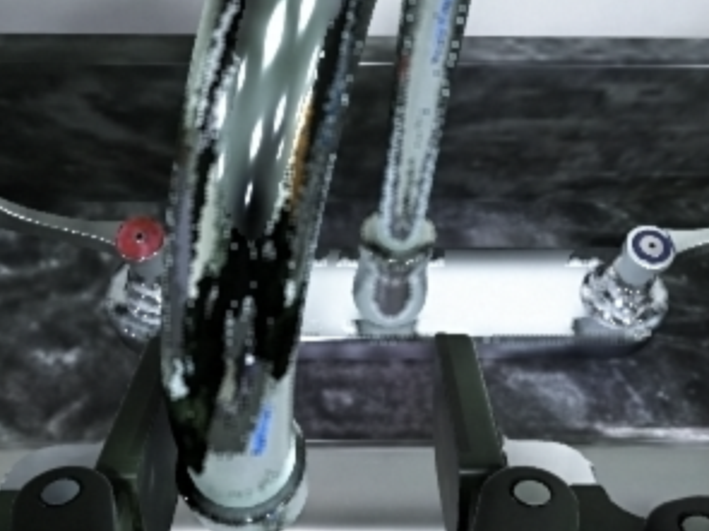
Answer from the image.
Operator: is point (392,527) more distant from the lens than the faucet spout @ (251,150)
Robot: yes
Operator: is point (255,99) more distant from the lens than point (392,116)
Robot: no
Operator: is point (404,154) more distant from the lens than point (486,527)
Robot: yes
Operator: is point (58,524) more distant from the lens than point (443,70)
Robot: no
